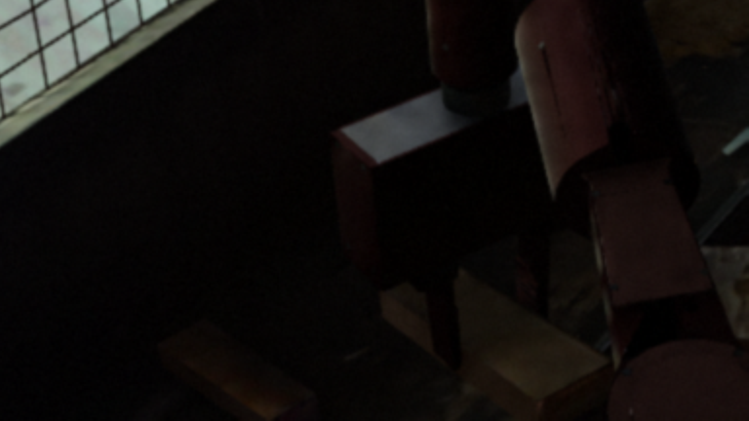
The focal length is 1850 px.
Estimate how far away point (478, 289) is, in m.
1.13
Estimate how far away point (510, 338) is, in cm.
107.0
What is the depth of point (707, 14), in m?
1.68
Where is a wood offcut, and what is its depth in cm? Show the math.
Position in the image: (227, 357)
Edges: (221, 407), (257, 354)
Apparent span = sqrt((257 - 221)**2 + (407 - 354)**2) = 64 px
Physical span ~ 4.6 cm
Distance from the camera = focal length * physical span / apparent span = 1850 * 4.6 / 64 = 133.0 cm
